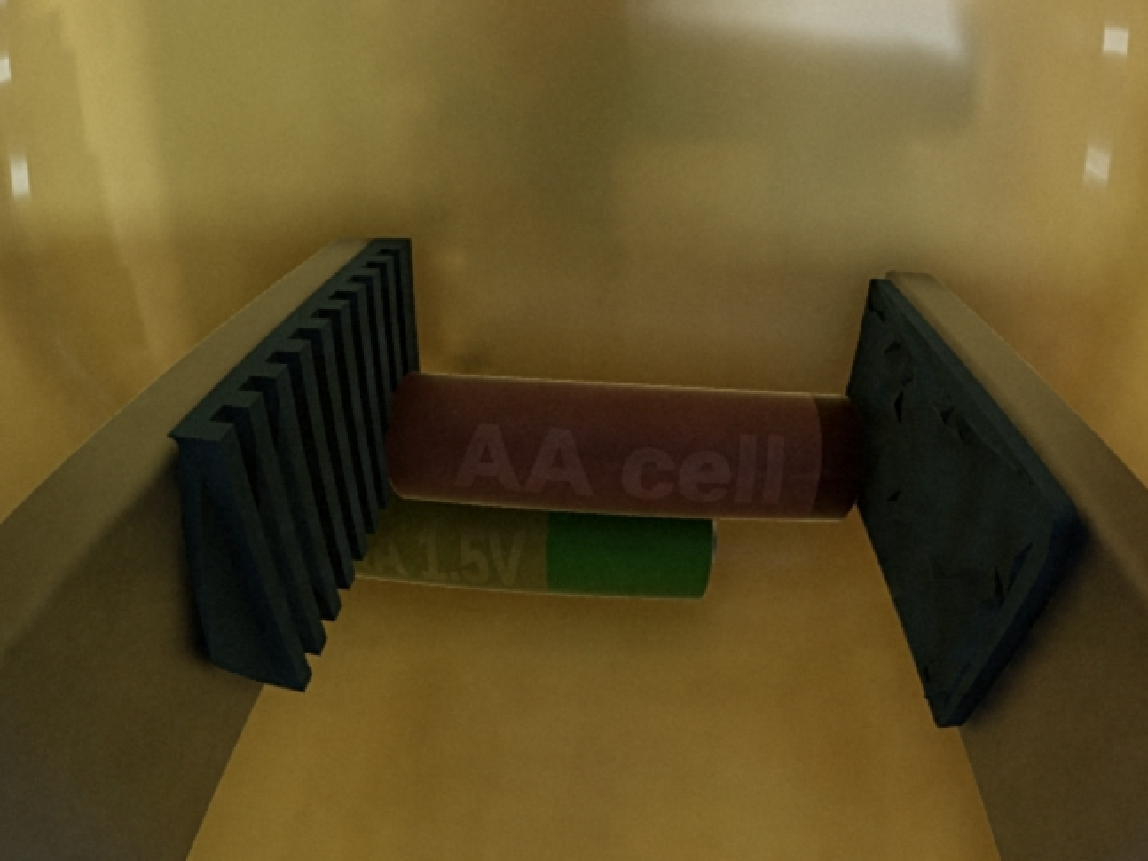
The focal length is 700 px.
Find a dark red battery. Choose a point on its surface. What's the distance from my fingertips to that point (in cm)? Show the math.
Where the fingertips would meet: pixel (630, 352), depth ≈ 7.7 cm
Dark red battery: pixel (774, 469), depth ≈ 6.8 cm
Forward = object depth - fingertip depth = 6.8 - 7.7 = -0.9 cm
Right of the fingertips ≈ 1.4 cm
Down from the fingertips ≈ 1.2 cm
Straight-line distance = √(forward² + right² + down²) = √((-0.9)² + 1.4² + 1.2²) = 2.1 cm
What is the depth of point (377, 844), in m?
0.056
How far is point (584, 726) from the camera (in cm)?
6.9
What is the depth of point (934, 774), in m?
0.060
